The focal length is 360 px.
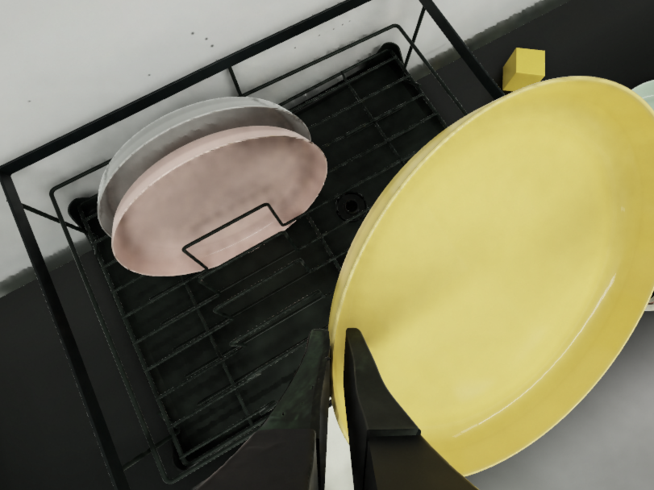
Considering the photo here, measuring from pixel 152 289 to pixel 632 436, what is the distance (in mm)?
508

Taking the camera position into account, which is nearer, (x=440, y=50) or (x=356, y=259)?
(x=356, y=259)

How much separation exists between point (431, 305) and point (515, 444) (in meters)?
0.105

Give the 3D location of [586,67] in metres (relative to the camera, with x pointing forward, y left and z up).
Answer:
(0.445, -0.331, 0.227)

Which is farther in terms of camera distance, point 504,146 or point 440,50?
point 440,50

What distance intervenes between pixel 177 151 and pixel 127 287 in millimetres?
225

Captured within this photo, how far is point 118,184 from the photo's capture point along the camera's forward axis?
0.879 feet

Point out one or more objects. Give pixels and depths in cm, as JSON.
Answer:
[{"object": "black dish rack", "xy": [84, 381], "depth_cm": 26.0}]

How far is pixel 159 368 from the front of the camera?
14.47 inches

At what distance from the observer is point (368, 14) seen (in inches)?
14.42

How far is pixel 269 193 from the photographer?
344 mm

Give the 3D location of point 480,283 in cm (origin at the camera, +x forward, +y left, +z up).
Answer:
(16.2, -6.9, -1.7)

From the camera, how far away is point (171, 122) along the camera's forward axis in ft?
0.731

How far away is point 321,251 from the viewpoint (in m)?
0.390

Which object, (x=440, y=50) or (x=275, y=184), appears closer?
(x=275, y=184)

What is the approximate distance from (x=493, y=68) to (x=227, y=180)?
374 mm

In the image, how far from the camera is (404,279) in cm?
14.4

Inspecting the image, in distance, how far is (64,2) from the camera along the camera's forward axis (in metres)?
0.219
